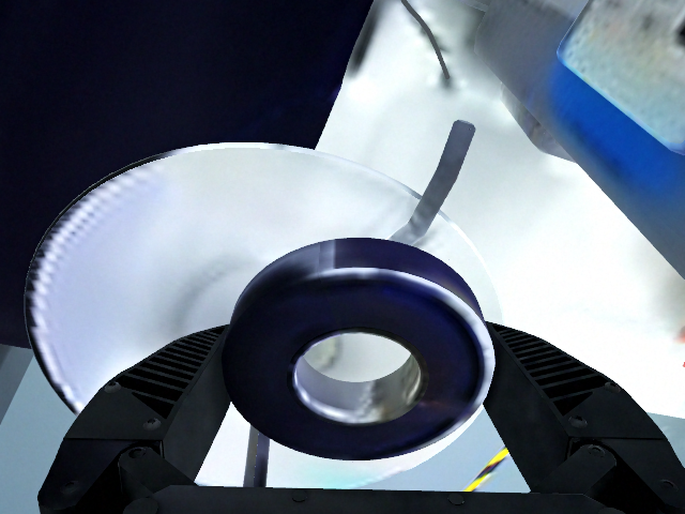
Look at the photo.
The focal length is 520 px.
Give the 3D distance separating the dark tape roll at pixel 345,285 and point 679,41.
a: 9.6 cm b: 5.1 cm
a: 9.6 cm

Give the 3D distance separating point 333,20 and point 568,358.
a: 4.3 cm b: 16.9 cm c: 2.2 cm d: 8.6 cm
b: 16.9 cm

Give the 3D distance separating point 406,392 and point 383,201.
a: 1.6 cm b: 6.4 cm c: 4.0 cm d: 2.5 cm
b: 6.4 cm

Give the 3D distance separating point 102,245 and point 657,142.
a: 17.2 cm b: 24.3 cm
a: 17.2 cm

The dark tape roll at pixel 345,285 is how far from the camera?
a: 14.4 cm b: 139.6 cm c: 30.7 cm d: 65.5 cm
a: 14.4 cm

